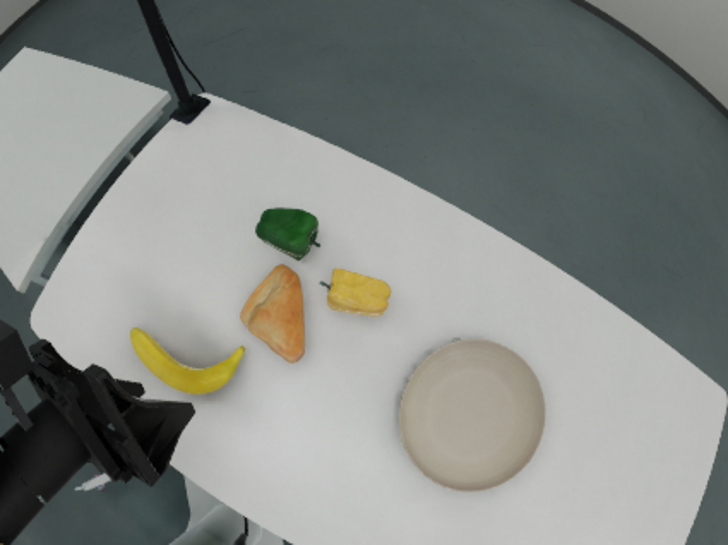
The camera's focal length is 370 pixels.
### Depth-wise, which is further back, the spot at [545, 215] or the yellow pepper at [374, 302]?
spot at [545, 215]

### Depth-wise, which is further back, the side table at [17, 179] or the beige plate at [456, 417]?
side table

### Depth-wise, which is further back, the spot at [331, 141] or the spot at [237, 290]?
spot at [331, 141]

